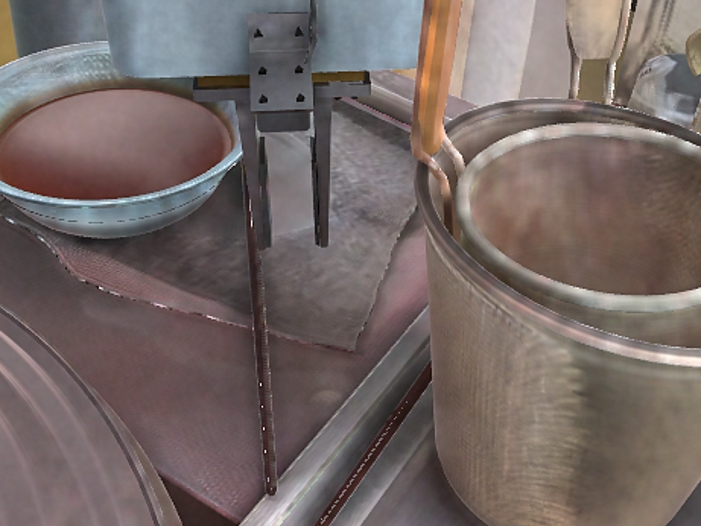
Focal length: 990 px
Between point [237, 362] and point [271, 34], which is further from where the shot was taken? Point [237, 362] is the farther one.
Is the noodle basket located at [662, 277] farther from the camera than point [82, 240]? no
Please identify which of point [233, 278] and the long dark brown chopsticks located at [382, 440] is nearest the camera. Closer: the long dark brown chopsticks located at [382, 440]
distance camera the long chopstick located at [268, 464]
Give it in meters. I'd estimate 0.438 metres.
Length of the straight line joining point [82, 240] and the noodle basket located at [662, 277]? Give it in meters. I get 0.328 metres.
